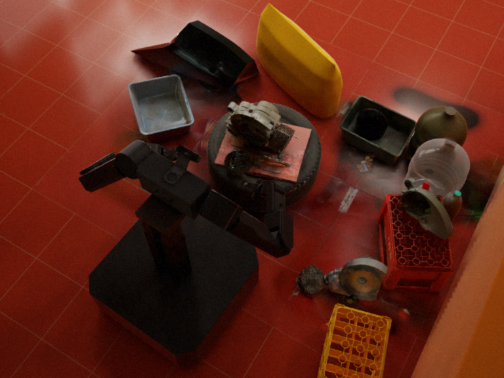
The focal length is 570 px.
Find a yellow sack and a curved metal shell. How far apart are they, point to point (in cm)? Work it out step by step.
Yellow sack: pixel (314, 80), depth ~ 315.9 cm
Curved metal shell: pixel (431, 216), depth ~ 264.5 cm
Offset across the image ~ 87.4 cm
Depth offset = 315.9 - 264.5 = 51.4 cm
Distance = sqrt(offset across the image**2 + depth offset**2) = sqrt(87.4**2 + 51.4**2) = 101.4 cm
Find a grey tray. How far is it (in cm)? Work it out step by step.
Pixel: (170, 107)
Edges: (153, 78), (170, 139)
Span in pixels = sqrt((170 - 153)**2 + (139 - 78)**2) = 63 px
True span ~ 37.5 cm
Depth = focal length * true span / span in pixels = 570 * 37.5 / 63 = 339.3 cm
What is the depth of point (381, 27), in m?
3.775
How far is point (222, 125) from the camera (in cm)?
307.6
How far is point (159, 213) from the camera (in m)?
2.165
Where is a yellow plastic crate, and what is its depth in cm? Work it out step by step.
Pixel: (350, 313)
Edges: (325, 340), (386, 352)
Span in pixels = sqrt((386 - 325)**2 + (352 - 340)**2) = 62 px
True span ~ 28.1 cm
Depth = focal length * true span / span in pixels = 570 * 28.1 / 62 = 258.3 cm
